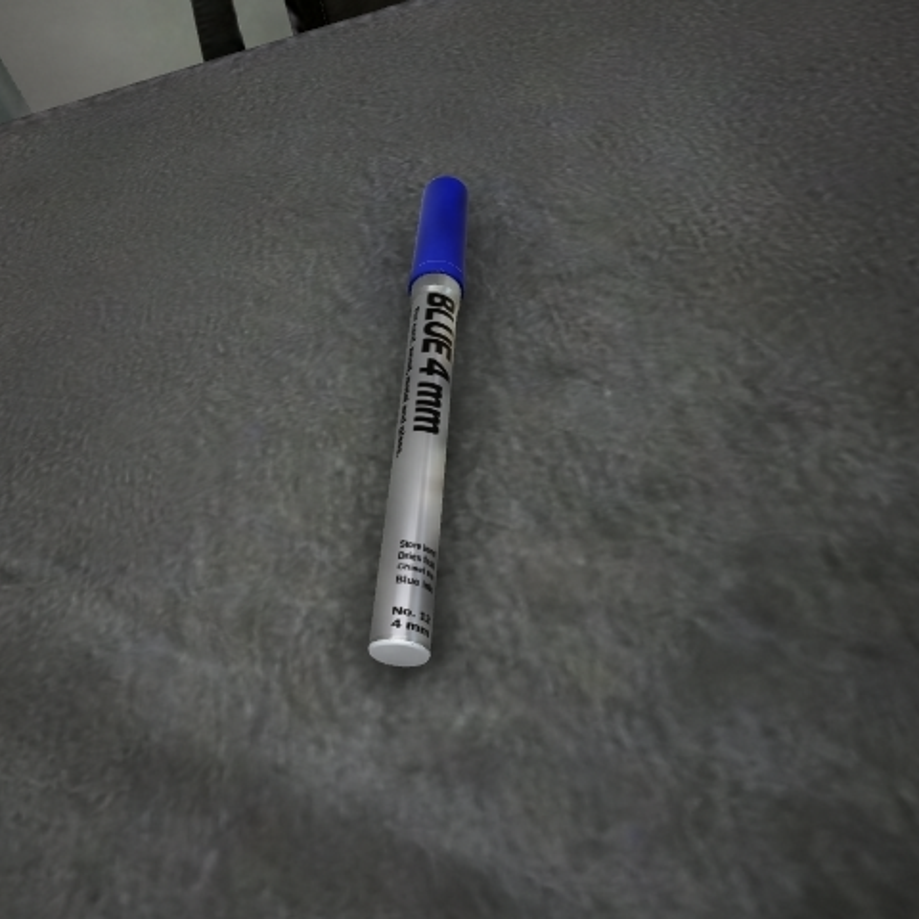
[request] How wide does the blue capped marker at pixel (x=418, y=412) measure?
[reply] 1.3 cm
